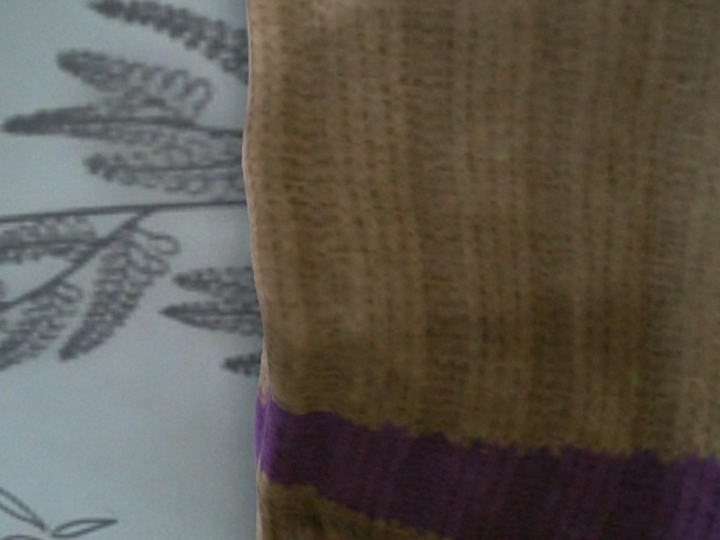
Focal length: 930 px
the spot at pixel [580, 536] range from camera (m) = 0.079
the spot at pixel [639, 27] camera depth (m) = 0.065
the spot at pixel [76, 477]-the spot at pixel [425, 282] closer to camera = spot at pixel [425, 282]
